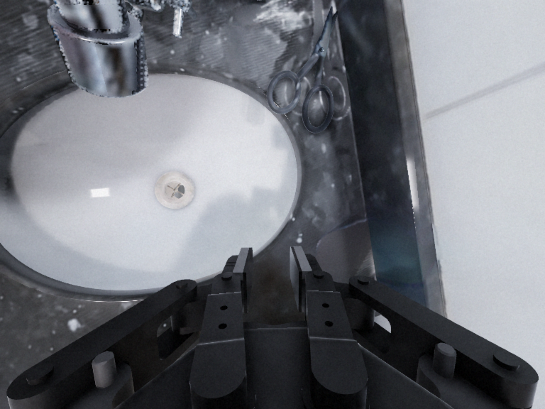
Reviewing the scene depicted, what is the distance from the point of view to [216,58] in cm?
26.6

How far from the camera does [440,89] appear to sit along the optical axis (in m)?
0.214

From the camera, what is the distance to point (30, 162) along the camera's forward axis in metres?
0.268

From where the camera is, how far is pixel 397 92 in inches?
9.25

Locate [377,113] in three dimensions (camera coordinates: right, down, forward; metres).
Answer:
(0.113, -0.097, 0.263)

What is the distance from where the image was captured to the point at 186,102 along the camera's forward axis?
31.7 cm

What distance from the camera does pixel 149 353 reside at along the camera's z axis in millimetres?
83

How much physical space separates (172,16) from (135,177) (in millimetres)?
207

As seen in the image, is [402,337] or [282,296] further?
[282,296]

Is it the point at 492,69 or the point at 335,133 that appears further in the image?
the point at 335,133

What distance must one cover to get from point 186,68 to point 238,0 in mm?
97

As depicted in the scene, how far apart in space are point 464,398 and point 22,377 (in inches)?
4.39

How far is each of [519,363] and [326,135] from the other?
0.267 meters

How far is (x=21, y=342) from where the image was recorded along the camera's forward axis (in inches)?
8.76

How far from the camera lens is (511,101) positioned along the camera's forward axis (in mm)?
168

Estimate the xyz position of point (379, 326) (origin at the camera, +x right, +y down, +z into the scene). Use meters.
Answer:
(0.047, 0.053, 0.106)

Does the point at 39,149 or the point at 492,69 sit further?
the point at 39,149
